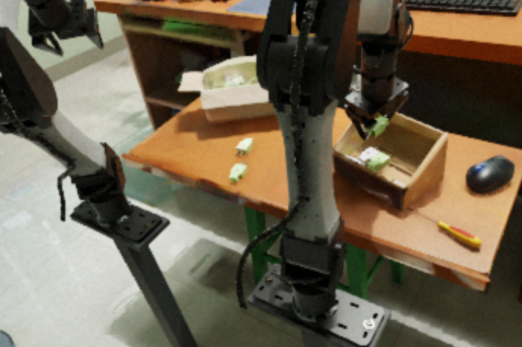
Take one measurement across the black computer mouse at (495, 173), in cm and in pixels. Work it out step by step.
True size ≈ 10.2 cm
Edge pixels: (467, 185), (514, 165)
Size in pixels = sqrt((514 - 467)^2 + (185 - 165)^2) = 51 px
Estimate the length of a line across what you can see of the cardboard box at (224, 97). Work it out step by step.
True size ≈ 16.1 cm
Edge pixels: (215, 65), (232, 121)
Size in pixels = sqrt((232 - 215)^2 + (121 - 65)^2) = 59 px
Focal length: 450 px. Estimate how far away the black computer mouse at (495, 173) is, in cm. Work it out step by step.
Depth = focal length * true size / size in pixels = 450 * 10.2 / 51 = 90.0 cm
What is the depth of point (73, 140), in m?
0.73
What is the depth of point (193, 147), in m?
1.11
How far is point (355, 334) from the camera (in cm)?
64.6
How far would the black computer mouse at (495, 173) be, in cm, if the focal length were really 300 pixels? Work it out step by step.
Depth = focal length * true size / size in pixels = 300 * 10.2 / 51 = 60.0 cm
